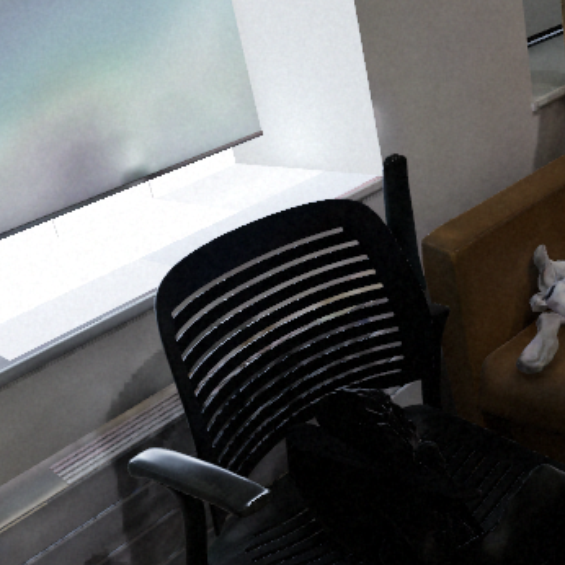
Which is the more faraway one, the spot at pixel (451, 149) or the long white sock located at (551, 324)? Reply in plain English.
Between the spot at pixel (451, 149) and the long white sock located at (551, 324), the one lying at greater depth is the spot at pixel (451, 149).
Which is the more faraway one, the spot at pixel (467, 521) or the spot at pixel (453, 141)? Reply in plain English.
Between the spot at pixel (467, 521) and the spot at pixel (453, 141), the one lying at greater depth is the spot at pixel (453, 141).
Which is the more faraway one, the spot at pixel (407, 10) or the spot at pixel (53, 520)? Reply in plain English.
Between the spot at pixel (407, 10) and the spot at pixel (53, 520), the one lying at greater depth is the spot at pixel (407, 10).
